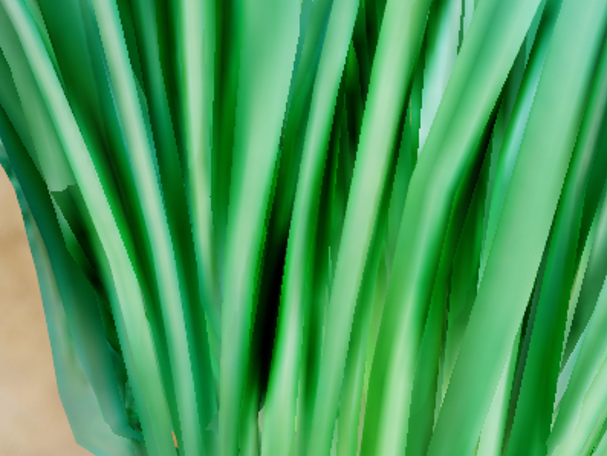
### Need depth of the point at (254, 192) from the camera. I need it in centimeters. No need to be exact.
9cm

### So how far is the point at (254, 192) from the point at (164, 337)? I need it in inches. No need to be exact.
1in

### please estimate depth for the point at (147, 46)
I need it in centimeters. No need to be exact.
9cm

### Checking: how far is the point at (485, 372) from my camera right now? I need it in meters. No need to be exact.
0.08m

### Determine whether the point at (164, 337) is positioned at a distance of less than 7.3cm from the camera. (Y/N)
N

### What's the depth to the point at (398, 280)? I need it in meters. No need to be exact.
0.08m

